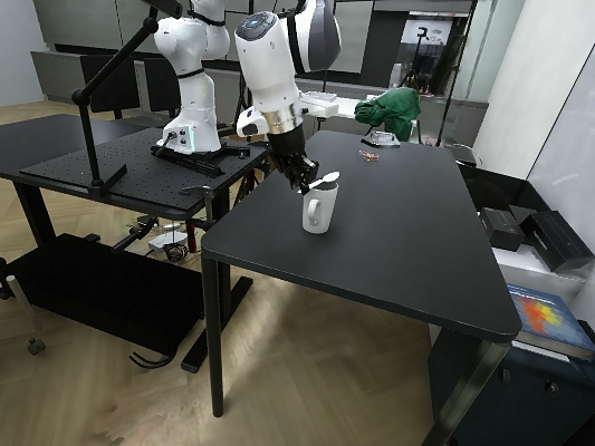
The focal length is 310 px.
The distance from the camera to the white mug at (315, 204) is 74.7 cm.
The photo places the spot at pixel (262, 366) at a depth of 130.6 cm.
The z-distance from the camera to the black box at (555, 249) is 113.0 cm.
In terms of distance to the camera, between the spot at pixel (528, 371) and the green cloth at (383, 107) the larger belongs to the green cloth at (383, 107).
